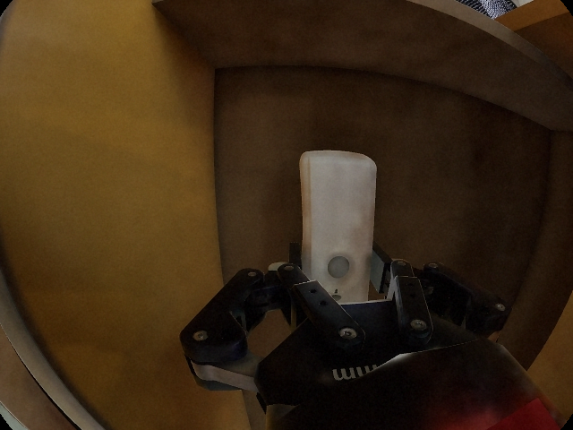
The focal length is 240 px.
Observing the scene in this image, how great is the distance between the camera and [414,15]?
0.072 m

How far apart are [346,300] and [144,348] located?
0.406 ft

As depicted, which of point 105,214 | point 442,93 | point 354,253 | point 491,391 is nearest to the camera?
point 491,391

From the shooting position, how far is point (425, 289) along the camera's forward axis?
0.376ft

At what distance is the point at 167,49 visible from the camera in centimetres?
8.8

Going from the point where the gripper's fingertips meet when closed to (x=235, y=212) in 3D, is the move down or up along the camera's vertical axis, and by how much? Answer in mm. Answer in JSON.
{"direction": "up", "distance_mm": 30}

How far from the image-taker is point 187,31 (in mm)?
96

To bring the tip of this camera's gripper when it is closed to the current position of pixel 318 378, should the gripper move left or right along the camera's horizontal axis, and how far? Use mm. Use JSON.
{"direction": "left", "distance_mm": 24}

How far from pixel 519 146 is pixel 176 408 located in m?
0.382

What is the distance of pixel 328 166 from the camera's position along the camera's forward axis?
13.3 centimetres

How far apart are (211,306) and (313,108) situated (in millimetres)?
155

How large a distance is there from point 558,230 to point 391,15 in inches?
13.09

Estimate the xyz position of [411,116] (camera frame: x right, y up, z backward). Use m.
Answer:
(0.106, 0.083, -0.173)

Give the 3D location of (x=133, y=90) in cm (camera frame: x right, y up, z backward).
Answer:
(-5.8, 4.7, -7.0)

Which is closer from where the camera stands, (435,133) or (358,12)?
(358,12)

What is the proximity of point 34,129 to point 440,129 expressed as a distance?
24.9 centimetres

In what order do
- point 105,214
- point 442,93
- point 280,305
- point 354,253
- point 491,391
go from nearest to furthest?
point 491,391 < point 105,214 < point 280,305 < point 354,253 < point 442,93

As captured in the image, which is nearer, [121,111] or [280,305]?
[121,111]

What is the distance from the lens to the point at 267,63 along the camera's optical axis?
159 mm

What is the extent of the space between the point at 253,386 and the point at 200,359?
2.0 centimetres

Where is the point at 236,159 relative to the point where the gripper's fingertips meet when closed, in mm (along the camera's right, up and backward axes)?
(-72, 72, -15)

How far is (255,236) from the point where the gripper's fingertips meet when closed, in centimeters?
6.8

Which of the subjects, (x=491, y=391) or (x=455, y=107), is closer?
(x=491, y=391)

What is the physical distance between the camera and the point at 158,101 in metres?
0.090

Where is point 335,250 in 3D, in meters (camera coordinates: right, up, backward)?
(0.029, -0.021, -0.140)

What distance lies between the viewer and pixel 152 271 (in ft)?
0.303

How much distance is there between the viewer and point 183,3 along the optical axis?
0.069 metres
